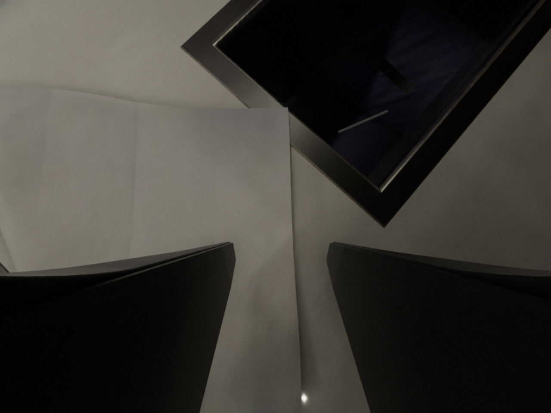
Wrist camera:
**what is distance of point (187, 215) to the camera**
about 13.6 cm

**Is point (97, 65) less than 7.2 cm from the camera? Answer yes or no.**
no

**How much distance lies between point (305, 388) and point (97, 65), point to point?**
about 25.3 cm

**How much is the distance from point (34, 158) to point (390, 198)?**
about 22.0 cm

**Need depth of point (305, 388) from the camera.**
about 13.0 cm

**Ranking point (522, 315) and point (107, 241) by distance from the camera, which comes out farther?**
point (107, 241)

